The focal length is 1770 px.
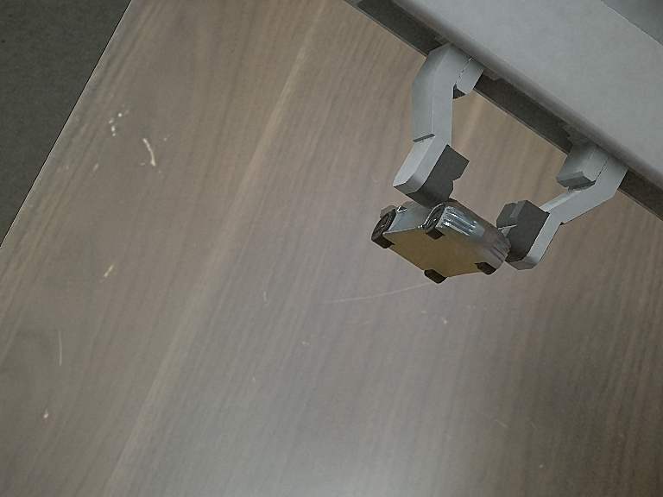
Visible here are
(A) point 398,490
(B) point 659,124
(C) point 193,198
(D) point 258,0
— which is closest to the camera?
(B) point 659,124

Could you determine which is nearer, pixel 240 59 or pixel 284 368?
pixel 284 368

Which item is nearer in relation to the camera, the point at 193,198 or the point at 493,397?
the point at 493,397

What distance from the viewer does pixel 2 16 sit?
222.9cm

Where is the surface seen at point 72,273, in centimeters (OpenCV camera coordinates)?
(-13.8, 1.3, 93.7)

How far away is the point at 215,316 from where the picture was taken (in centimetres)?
92.2

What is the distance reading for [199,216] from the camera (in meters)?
0.960

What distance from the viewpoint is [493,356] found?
2.980ft

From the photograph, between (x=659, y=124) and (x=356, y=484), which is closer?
(x=659, y=124)

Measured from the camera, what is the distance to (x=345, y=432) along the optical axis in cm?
88.1

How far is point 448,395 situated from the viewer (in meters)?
0.894

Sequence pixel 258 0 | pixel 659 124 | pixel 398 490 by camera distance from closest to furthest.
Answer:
pixel 659 124, pixel 398 490, pixel 258 0

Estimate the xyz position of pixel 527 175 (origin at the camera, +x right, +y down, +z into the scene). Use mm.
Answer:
(109, -40, 978)

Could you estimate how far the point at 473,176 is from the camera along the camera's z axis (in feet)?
3.207

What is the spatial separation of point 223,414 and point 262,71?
0.230 metres

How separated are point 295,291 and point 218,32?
191mm

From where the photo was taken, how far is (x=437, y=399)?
89.3cm

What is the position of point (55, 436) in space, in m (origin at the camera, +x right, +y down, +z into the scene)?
(-0.137, 0.093, 0.879)

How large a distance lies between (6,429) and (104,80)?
233 mm

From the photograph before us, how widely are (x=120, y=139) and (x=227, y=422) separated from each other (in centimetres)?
19.5

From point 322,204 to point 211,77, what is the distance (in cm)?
11.2

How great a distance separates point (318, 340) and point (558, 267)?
0.136 metres

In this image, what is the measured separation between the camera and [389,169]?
0.980m
